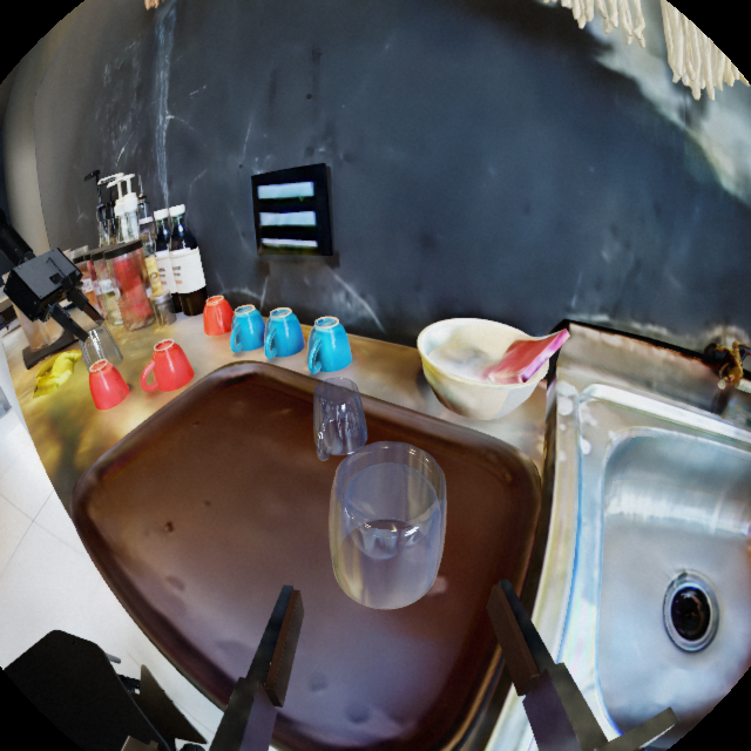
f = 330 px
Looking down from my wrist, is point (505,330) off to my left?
no

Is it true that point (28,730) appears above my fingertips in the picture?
no

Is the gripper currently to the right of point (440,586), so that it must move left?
no

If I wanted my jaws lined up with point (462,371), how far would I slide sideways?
right: 3.8 inches

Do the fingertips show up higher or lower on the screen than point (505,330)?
lower

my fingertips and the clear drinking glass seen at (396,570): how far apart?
1.8 inches

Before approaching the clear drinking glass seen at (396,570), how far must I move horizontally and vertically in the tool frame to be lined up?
right: 0.1 inches; down: 0.8 inches

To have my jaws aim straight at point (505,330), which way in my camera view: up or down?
up

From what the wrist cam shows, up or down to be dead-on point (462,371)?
up

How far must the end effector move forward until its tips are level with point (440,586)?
3.1 inches

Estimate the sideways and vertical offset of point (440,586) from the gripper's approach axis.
right: 1.5 inches; down: 2.9 inches

